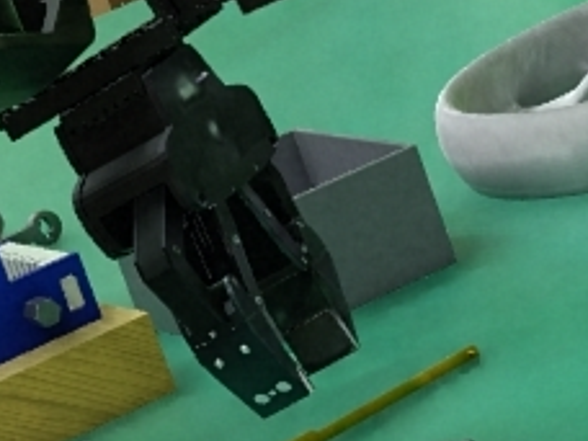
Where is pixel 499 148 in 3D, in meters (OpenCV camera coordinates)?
(0.102, -0.036, 2.423)

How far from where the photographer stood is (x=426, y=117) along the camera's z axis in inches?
106.64

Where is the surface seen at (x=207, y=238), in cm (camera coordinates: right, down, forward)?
(-3.6, 0.7, 202.7)

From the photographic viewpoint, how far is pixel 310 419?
85.64 inches

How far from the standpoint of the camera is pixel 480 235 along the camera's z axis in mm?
2396

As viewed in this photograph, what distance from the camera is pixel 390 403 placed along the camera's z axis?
2.141 metres

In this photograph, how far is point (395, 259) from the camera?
2.344 m

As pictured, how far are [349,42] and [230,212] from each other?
95.8 centimetres

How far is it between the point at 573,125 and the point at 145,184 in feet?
1.419

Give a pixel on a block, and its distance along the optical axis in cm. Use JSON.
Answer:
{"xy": [39, 411], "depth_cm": 228.1}

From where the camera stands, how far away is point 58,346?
2.297 meters

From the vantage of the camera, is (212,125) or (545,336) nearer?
(212,125)

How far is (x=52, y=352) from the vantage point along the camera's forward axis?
2290mm

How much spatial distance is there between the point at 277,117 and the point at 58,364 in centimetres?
59.4

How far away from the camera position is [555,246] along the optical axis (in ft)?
7.621

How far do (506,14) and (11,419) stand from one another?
72.1cm
